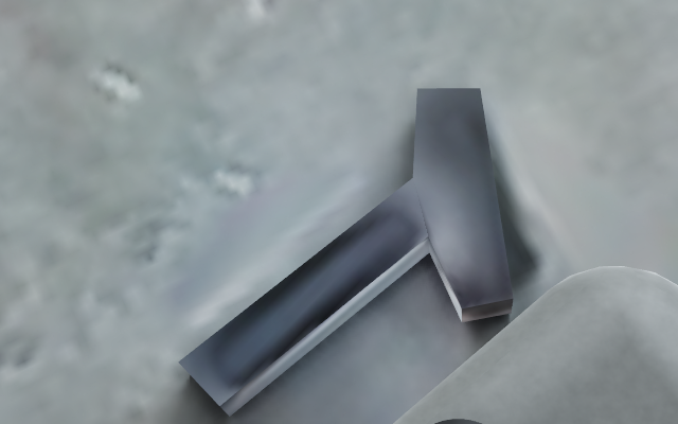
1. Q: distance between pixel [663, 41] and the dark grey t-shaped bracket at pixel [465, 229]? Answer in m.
0.160
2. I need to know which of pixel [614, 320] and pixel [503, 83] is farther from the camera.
pixel [503, 83]
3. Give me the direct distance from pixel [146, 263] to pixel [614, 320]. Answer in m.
0.310
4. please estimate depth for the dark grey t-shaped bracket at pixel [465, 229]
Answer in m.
0.686
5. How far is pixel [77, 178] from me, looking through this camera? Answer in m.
0.745
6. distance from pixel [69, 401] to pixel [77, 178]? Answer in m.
0.121
